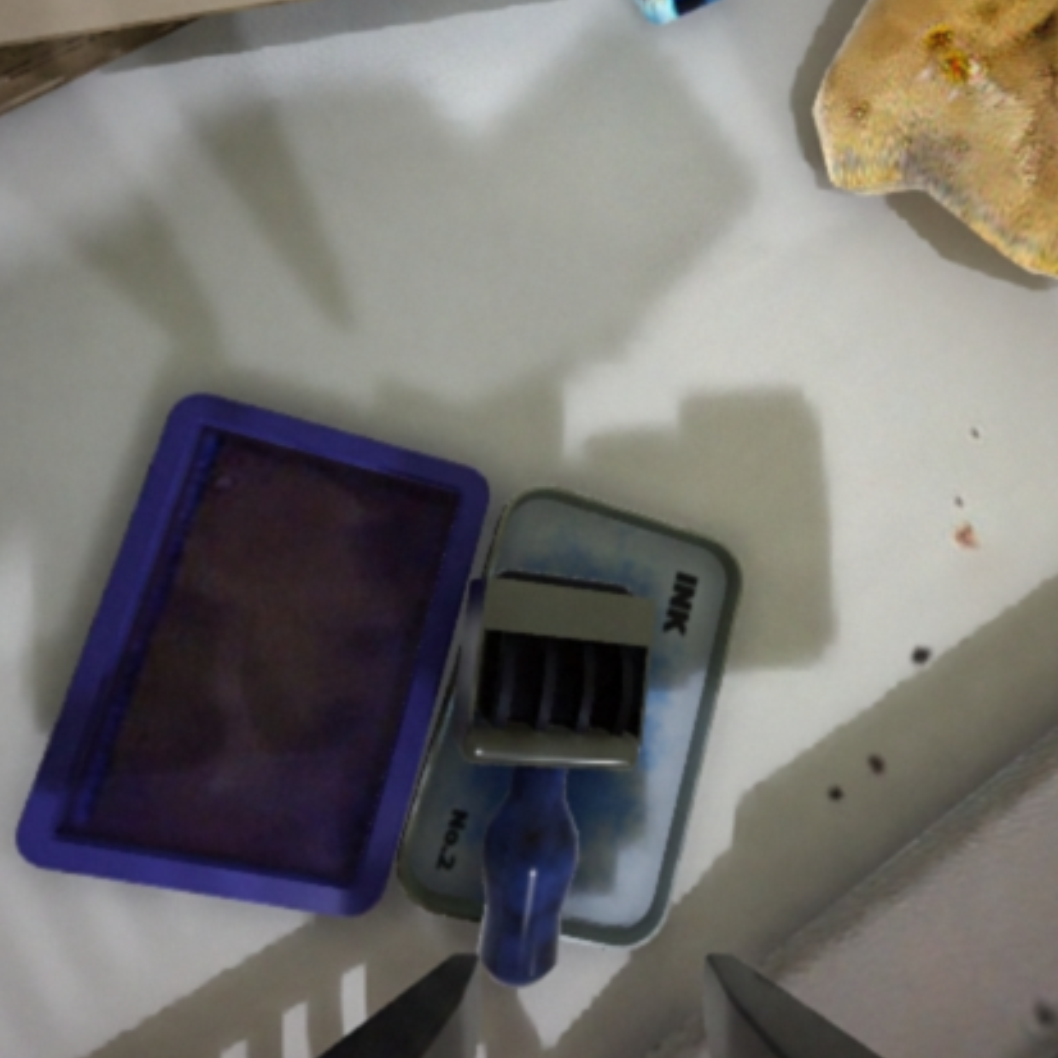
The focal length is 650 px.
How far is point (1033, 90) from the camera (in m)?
0.158
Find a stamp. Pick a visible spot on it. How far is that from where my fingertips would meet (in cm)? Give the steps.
Where the fingertips would meet: at (592, 975), depth ≈ 9.4 cm
Stamp: at (587, 690), depth ≈ 13.9 cm
Ahead = object depth - fingertip depth = 13.9 - 9.4 = 4.5 cm
Right of the fingertips ≈ 0.0 cm
Down from the fingertips ≈ -3.1 cm
Total distance = √(ahead² + right² + down²) = √(4.5² + 0.0² + (-3.1)²) = 5.5 cm
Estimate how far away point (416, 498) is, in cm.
16.3
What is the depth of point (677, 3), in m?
0.194
